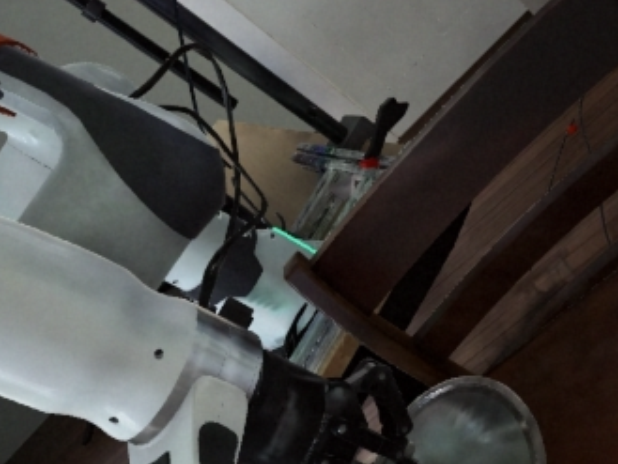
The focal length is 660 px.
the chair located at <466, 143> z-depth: 60 cm
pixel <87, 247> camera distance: 42 cm
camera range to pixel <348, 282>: 65 cm
